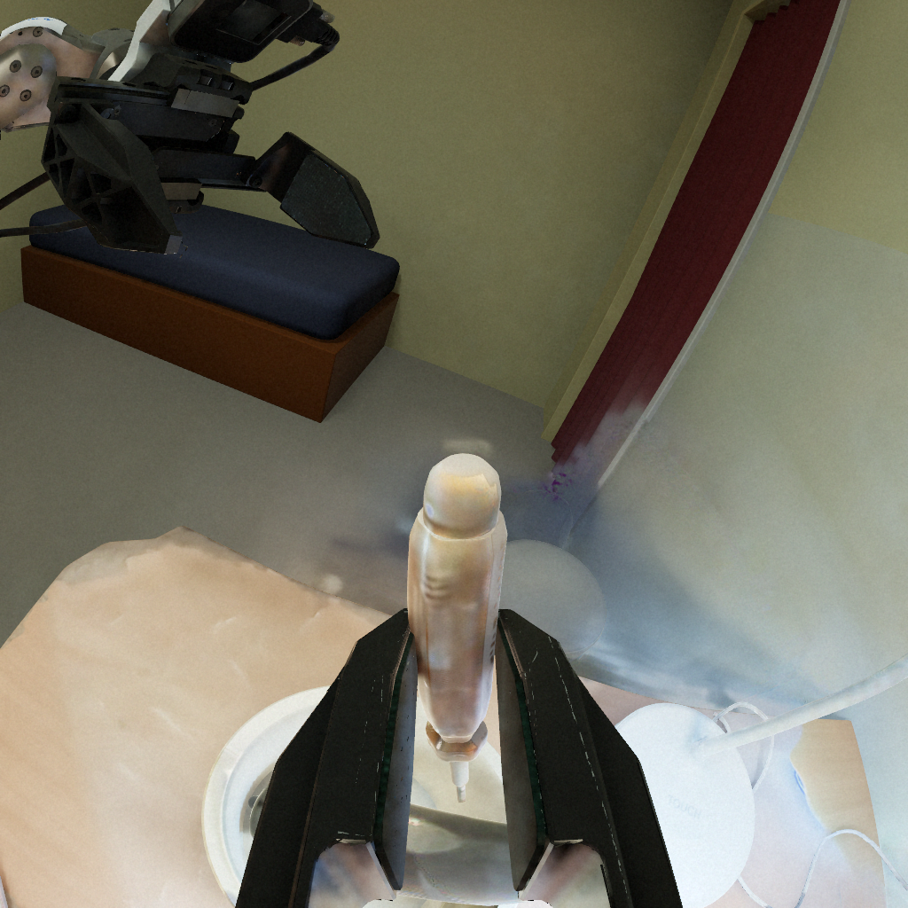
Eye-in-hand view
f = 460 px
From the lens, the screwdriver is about 6 cm away.
